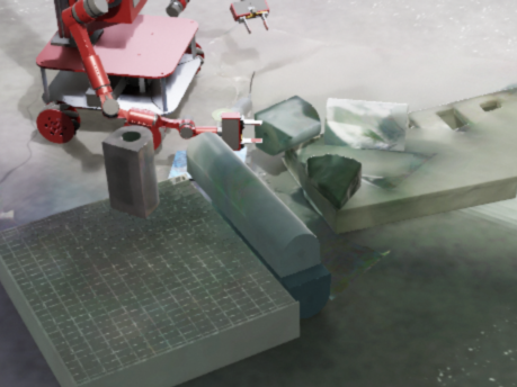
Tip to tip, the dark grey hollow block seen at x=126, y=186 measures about 0.33 m.
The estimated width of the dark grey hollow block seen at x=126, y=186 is 0.19 m.
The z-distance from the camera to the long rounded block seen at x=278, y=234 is 3.97 m.
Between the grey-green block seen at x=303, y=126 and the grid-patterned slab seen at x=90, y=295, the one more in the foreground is the grid-patterned slab.
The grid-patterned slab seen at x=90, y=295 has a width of 0.81 m.
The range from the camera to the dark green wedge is 4.47 m.
